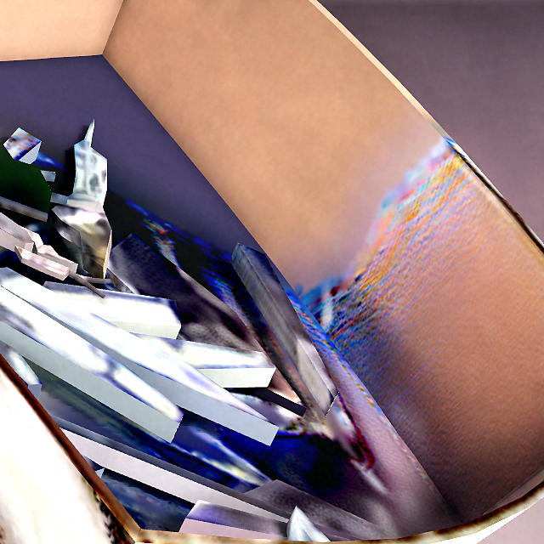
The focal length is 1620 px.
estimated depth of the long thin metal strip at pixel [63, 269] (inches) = 30.3
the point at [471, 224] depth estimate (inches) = 30.4
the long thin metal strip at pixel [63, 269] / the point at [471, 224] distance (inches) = 7.7
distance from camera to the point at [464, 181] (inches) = 30.6
